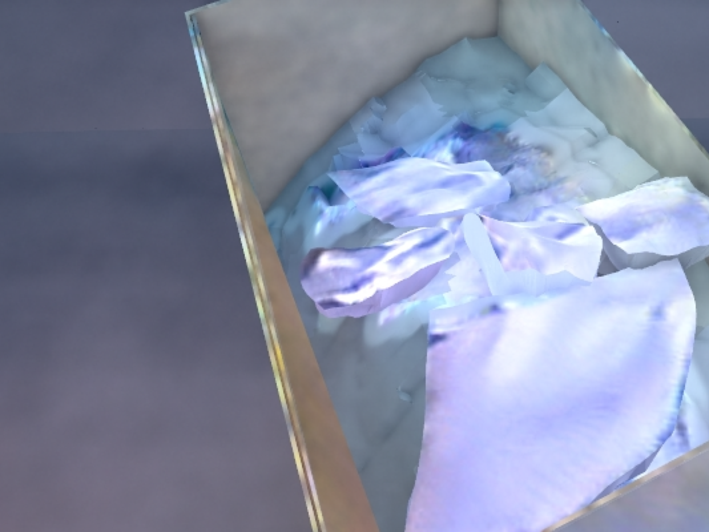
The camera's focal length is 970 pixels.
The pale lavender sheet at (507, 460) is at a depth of 67 cm.
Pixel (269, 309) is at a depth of 66 cm.
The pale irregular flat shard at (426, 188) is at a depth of 85 cm.
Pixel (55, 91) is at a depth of 161 cm.
